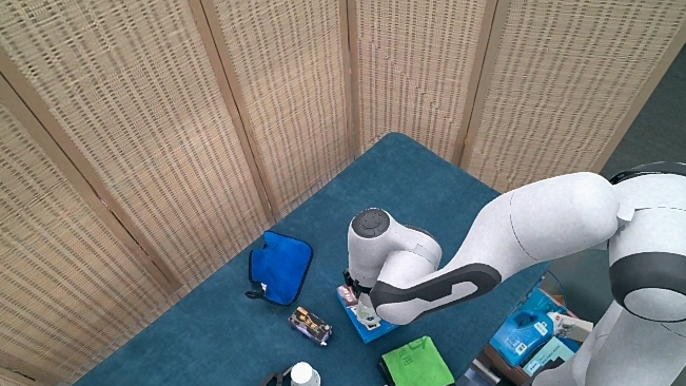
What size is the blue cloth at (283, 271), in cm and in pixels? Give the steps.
Real size ~ 17.7 cm
Opposite edges: (248, 260), (305, 279)
Apparent size = sqrt((305 - 248)**2 + (279 - 260)**2) = 60 px
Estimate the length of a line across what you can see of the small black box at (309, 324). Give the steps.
Real size ~ 11.4 cm
Opposite edges: (292, 313), (328, 337)
Apparent size = sqrt((328 - 292)**2 + (337 - 313)**2) = 43 px
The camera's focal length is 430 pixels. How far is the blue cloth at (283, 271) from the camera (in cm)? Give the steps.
Distance = focal length * real size / apparent size = 430 * 17.7 / 60 = 126.8 cm
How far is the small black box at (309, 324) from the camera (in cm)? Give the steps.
Distance = focal length * real size / apparent size = 430 * 11.4 / 43 = 114.0 cm
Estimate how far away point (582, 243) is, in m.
0.541
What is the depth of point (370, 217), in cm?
78.0
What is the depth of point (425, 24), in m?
1.455
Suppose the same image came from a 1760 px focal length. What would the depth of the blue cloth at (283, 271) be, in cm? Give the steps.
Distance = focal length * real size / apparent size = 1760 * 17.7 / 60 = 519.2 cm
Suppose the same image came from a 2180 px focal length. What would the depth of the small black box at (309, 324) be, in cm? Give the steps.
Distance = focal length * real size / apparent size = 2180 * 11.4 / 43 = 578.0 cm
